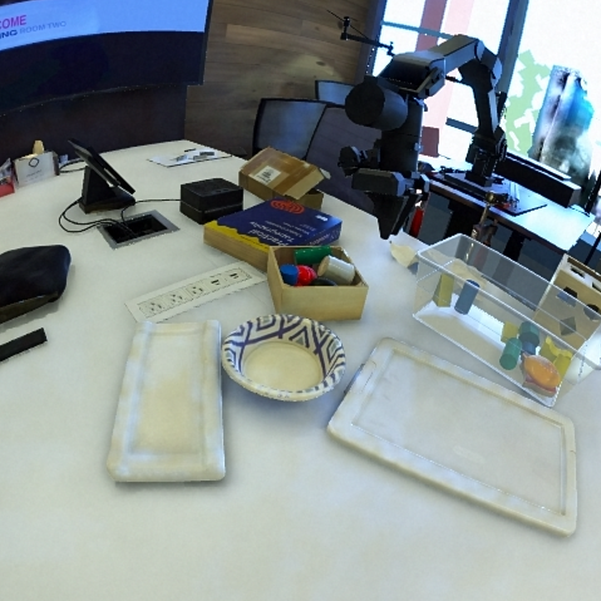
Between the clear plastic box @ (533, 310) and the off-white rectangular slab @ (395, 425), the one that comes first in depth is the off-white rectangular slab.
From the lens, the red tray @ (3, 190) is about 0.95 m away.
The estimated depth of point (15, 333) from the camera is 0.44 m.
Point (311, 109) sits 1.74 m from the camera.
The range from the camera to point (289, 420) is 0.39 m.
